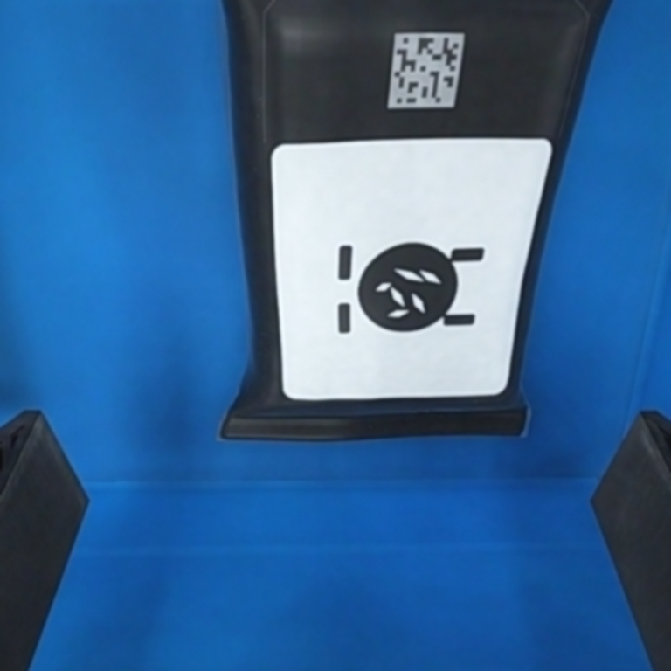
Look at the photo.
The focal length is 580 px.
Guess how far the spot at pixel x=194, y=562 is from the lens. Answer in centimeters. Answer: 16.7 centimeters
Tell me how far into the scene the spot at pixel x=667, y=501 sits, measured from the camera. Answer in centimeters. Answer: 8.4 centimeters
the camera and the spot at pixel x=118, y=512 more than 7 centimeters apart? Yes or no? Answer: yes
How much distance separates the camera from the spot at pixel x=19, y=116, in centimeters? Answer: 14.9 centimeters
